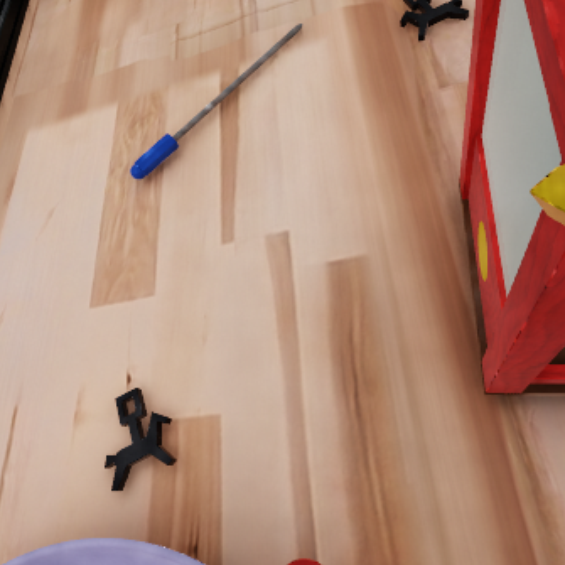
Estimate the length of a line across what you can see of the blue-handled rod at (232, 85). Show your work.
Actual size ≈ 16.9 cm
Edge pixels: (132, 176), (301, 24)
Size in the image = √((301 − 132)² + (176 − 24)²) = 227 px
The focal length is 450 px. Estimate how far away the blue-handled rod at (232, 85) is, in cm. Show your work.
Distance = focal length × actual size ÷ size in the image = 450 × 16.9 ÷ 227 = 33.5 cm
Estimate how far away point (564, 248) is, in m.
0.079
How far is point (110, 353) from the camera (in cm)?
26.7
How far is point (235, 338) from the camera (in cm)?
24.8
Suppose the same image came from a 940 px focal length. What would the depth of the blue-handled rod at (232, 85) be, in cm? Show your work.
Distance = focal length × actual size ÷ size in the image = 940 × 16.9 ÷ 227 = 70.0 cm
